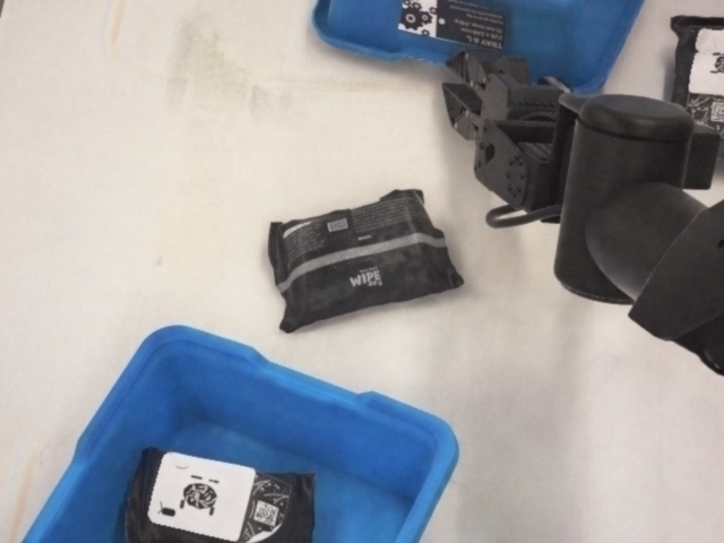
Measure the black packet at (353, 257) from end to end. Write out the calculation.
Physical span ≈ 12.8 cm
Endpoints: (274, 279), (444, 233)
Span in pixels = √((444 - 274)² + (279 - 233)²) = 176 px
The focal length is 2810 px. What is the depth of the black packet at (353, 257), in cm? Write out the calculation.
Distance from the camera = focal length · physical span / span in pixels = 2810 · 12.8 / 176 = 204.4 cm
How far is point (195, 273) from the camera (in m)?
2.07
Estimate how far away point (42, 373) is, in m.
2.03
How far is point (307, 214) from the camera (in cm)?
209.7
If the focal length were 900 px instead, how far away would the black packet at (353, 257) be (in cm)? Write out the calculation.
Distance from the camera = focal length · physical span / span in pixels = 900 · 12.8 / 176 = 65.5 cm
